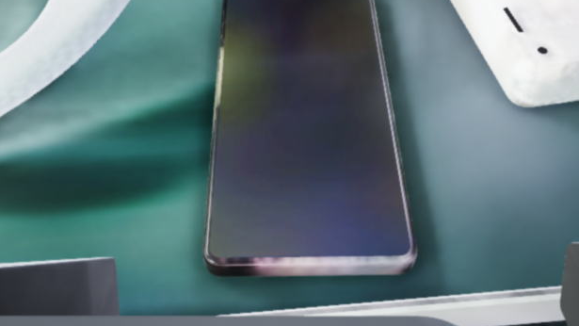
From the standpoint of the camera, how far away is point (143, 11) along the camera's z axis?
0.961 ft

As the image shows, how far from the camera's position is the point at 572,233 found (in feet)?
0.706

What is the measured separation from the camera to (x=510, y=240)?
21.3 cm

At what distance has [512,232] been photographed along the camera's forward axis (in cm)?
21.5

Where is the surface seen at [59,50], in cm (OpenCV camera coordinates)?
(-8.7, -4.2, 23.0)

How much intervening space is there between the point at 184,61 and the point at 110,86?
3.4 centimetres

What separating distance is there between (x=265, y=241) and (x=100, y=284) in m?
0.095

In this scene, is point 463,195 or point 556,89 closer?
point 463,195

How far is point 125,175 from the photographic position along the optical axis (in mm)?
230

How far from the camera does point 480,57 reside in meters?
0.273

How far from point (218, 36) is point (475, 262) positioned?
15.2 cm

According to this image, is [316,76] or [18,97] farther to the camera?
[316,76]

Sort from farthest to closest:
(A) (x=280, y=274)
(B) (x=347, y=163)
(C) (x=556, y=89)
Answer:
1. (C) (x=556, y=89)
2. (B) (x=347, y=163)
3. (A) (x=280, y=274)

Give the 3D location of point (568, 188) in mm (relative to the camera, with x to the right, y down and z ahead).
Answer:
(103, 10, 227)

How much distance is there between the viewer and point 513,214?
0.722 ft

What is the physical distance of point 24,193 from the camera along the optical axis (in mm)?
225

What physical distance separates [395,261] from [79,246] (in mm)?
108

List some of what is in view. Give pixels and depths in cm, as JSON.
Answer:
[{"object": "black phone", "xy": [323, 138], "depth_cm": 22.9}]
